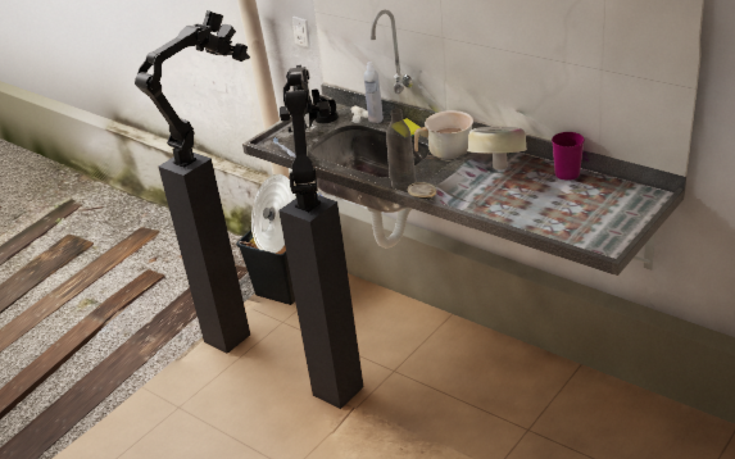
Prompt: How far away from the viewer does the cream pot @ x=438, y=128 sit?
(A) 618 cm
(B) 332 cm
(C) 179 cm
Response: B

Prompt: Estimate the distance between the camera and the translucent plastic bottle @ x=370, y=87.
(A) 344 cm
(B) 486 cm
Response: A

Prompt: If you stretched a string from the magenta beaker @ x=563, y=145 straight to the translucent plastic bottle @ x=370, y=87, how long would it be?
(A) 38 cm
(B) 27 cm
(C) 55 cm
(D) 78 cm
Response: D

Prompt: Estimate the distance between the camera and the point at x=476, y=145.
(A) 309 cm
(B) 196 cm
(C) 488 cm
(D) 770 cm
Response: A

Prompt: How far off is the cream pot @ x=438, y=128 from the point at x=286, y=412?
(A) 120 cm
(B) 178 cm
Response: A

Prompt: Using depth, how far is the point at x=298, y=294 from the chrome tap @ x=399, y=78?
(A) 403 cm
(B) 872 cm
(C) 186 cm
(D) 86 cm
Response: D

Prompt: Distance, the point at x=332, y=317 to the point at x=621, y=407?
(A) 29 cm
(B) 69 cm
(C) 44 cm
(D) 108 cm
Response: D

